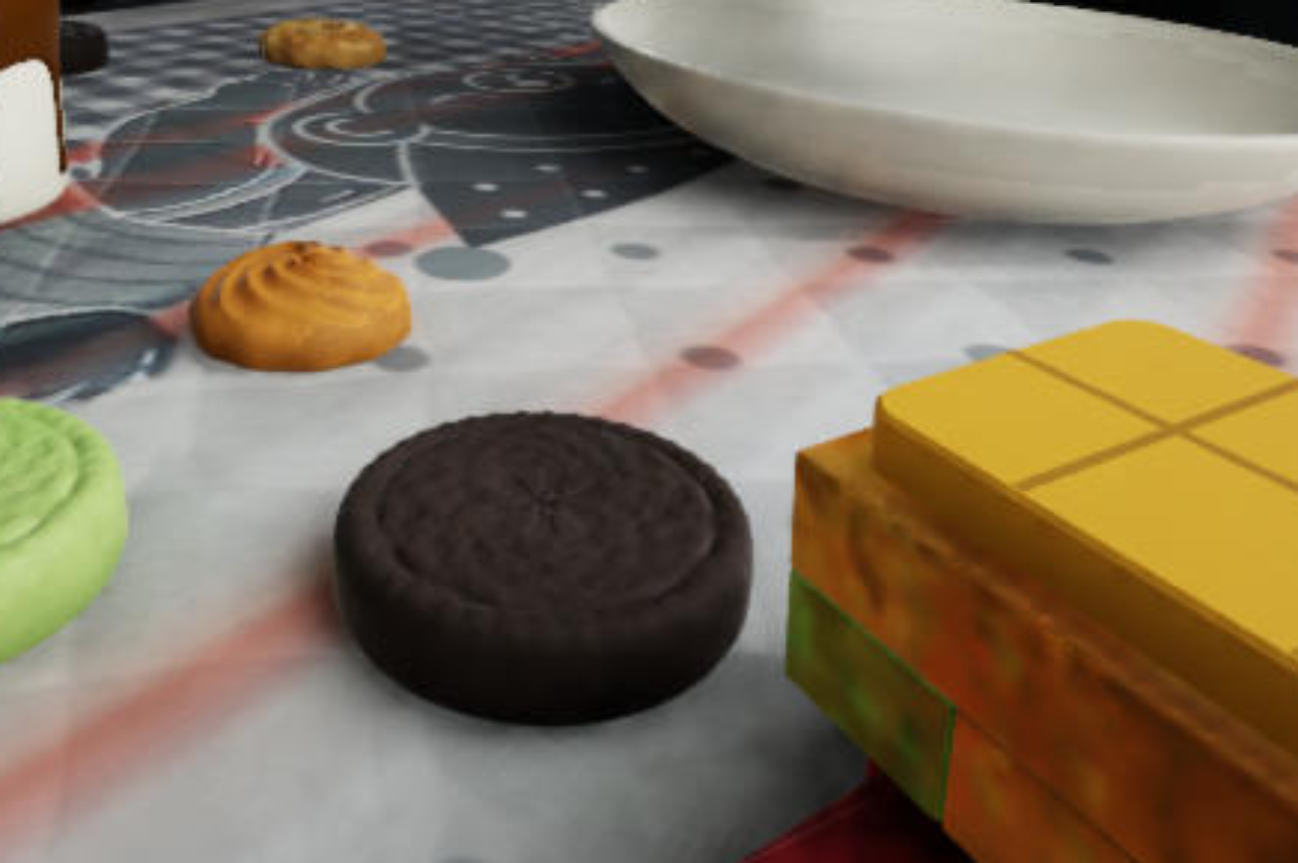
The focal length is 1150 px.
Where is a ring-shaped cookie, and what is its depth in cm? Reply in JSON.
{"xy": [349, 46], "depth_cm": 35.6}
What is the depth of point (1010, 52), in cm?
36.9
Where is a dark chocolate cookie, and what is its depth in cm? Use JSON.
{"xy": [659, 569], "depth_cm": 10.8}
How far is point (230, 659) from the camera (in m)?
0.109
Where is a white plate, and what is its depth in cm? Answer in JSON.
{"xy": [778, 63], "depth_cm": 35.9}
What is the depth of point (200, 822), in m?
0.091
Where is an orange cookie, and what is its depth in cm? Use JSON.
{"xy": [284, 328], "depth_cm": 16.2}
